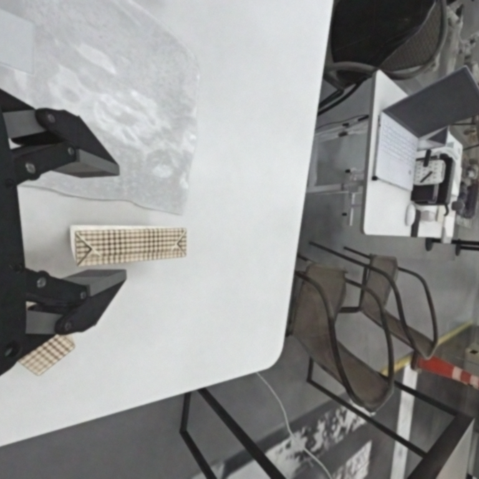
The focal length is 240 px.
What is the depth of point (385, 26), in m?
0.972
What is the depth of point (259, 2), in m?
0.416
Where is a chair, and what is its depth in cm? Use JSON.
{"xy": [319, 295], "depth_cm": 126.3}
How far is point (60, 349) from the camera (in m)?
0.202
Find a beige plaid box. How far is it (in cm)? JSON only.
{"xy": [91, 252], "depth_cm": 20.3}
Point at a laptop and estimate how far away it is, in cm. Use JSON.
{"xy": [438, 105], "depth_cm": 88.4}
